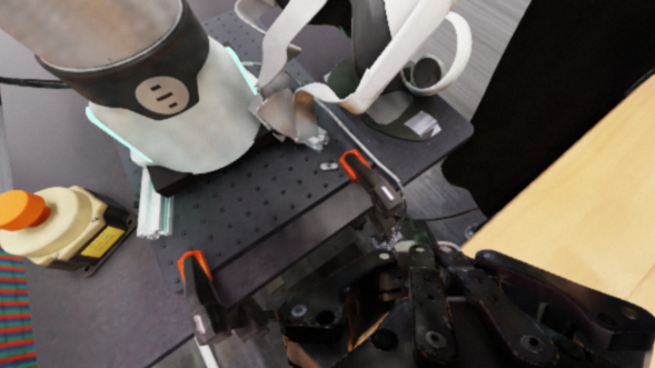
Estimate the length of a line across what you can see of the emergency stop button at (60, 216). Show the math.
Real size ≈ 8.9 cm
Endpoints: (46, 267), (69, 187)
Apparent size = √((69 - 46)² + (267 - 187)²) = 83 px
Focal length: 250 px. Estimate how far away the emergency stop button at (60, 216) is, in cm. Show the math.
Distance = focal length × real size / apparent size = 250 × 8.9 / 83 = 26.8 cm
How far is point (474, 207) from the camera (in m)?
1.205
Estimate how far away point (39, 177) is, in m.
0.364
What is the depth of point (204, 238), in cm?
30.7
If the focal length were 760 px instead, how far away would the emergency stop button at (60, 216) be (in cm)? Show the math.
Distance = focal length × real size / apparent size = 760 × 8.9 / 83 = 81.5 cm
